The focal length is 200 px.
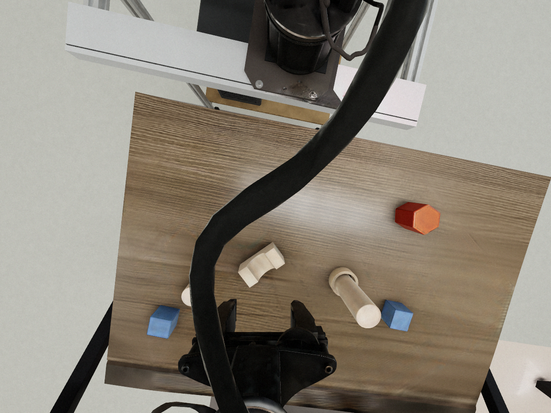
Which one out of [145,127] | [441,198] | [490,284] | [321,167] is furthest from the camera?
[490,284]

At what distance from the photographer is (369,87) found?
0.093 ft

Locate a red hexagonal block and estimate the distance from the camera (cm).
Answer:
(414, 218), 27.3 cm

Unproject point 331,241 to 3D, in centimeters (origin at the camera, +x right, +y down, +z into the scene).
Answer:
(8.7, 5.5, 31.4)

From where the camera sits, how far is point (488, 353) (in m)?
0.35

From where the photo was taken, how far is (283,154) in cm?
29.6

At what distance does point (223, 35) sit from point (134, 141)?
400 mm

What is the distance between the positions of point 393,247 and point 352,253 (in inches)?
2.57

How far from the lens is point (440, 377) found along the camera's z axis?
35.0 centimetres

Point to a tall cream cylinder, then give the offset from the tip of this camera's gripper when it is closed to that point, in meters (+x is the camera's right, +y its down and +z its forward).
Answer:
[360,310], offset (0.109, 0.017, 0.036)

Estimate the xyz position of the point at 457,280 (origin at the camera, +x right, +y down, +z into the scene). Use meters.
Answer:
(0.298, 0.121, 0.331)

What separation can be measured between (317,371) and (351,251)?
21.2 centimetres

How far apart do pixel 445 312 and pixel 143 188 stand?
0.52 meters

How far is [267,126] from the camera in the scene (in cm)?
29.0

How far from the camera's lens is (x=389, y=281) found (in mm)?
326

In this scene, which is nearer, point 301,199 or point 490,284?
point 301,199

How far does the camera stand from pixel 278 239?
310 millimetres

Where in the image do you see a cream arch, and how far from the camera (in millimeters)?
(277, 260), 283 millimeters

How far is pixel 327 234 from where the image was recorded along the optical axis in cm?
31.2

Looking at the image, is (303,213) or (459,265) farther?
(459,265)
